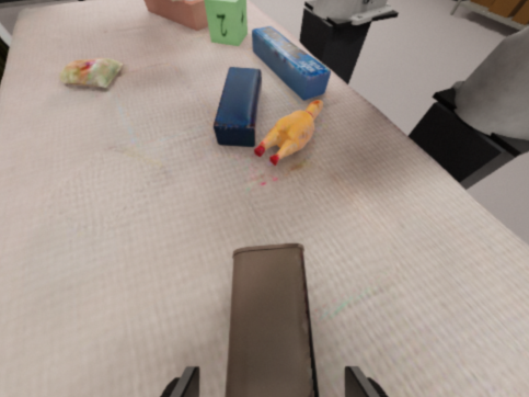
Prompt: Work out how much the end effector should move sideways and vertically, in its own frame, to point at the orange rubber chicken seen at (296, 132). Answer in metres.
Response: Right: 0.040 metres, up: 0.220 metres.

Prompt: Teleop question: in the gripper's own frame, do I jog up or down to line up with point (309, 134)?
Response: Up.

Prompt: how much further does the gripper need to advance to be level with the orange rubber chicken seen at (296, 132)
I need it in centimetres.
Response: About 13.7 centimetres.

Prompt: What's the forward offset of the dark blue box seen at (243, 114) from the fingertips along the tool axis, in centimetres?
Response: About 15.4 centimetres.

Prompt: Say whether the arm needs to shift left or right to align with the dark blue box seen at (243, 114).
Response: Left.

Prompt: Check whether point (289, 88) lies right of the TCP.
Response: Yes.

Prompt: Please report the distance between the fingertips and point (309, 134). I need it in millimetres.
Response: About 276 millimetres.

